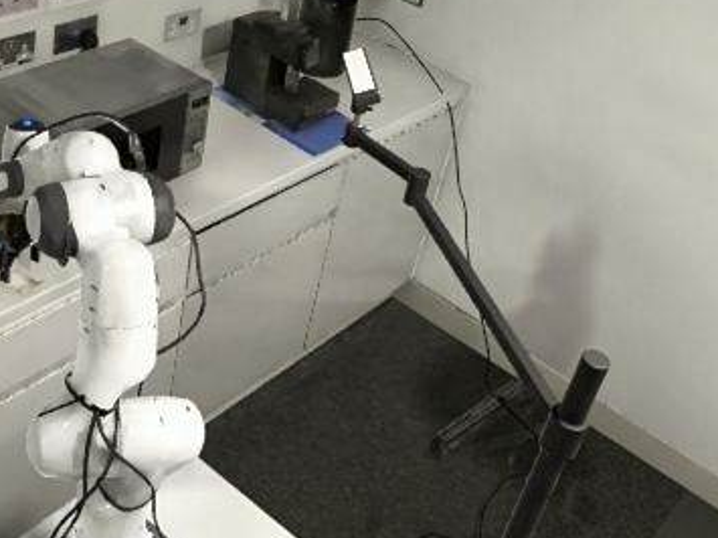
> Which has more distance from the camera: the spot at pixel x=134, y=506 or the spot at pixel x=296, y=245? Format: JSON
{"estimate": "spot at pixel x=296, y=245"}
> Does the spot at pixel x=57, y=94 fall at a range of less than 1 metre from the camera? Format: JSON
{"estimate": false}
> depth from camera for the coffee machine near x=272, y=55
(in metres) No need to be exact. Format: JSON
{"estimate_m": 2.6}
